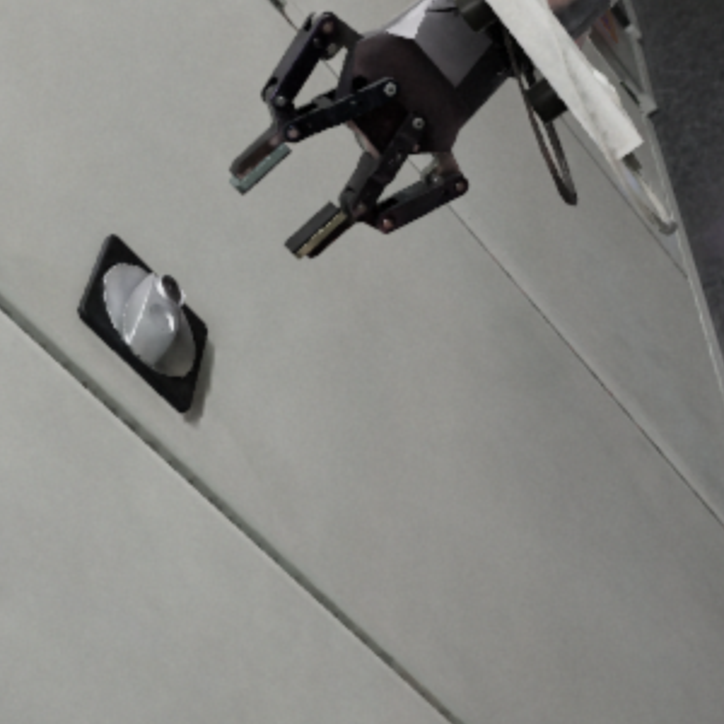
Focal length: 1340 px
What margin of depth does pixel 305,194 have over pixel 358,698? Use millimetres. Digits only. 303
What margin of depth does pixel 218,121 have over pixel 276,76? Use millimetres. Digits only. 263
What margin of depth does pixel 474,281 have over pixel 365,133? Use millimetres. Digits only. 544
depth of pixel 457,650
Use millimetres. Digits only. 881
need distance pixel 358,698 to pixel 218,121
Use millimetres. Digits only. 448
